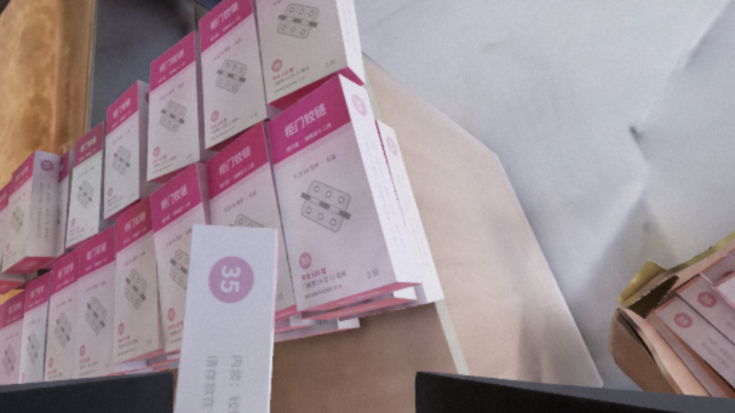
Question: Who's farther from the camera here, the spot at pixel (363, 257) or the spot at pixel (231, 222)?
Answer: The spot at pixel (231, 222).

Question: How far does the spot at pixel (23, 204) lie from the point of view of this shot (cm)?
Answer: Around 41.0 centimeters.

Question: The spot at pixel (188, 11) is how far from the camera (cm)?
Answer: Around 136.5 centimeters.

Question: what depth is the spot at pixel (164, 292) at
I need it in cm.
Answer: Around 30.0 centimeters.

Question: Who is nearer to the camera, the spot at pixel (193, 284) or the spot at pixel (337, 198)?
Answer: The spot at pixel (193, 284).

Question: Any idea how far the spot at pixel (363, 257) is from the spot at pixel (164, 292) (cm)?
Answer: Around 17.9 centimeters.

